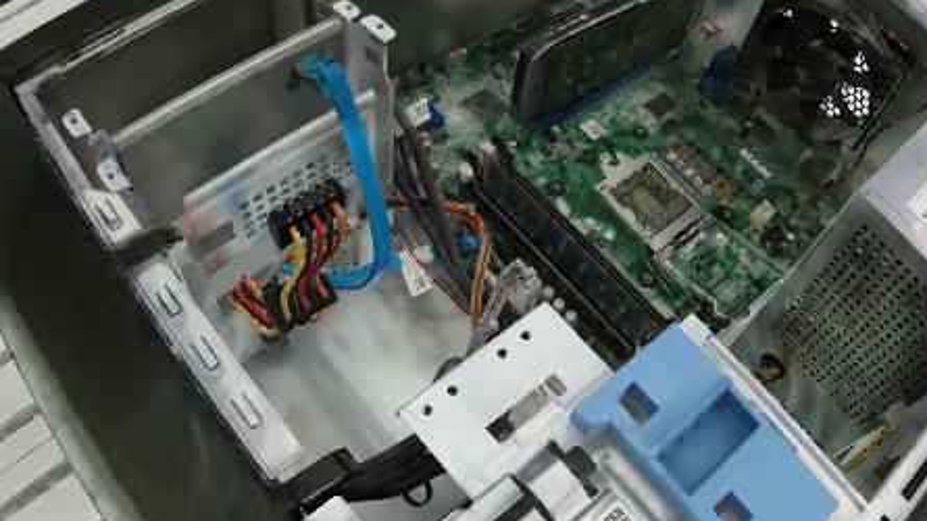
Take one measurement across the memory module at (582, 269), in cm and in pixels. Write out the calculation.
Physical span ≈ 13.2 cm
Endpoints: (479, 166), (649, 337)
Span in the image = √((649 - 479)² + (337 - 166)²) = 241 px
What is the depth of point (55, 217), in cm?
24.6
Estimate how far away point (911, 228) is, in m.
0.287
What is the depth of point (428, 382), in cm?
41.0
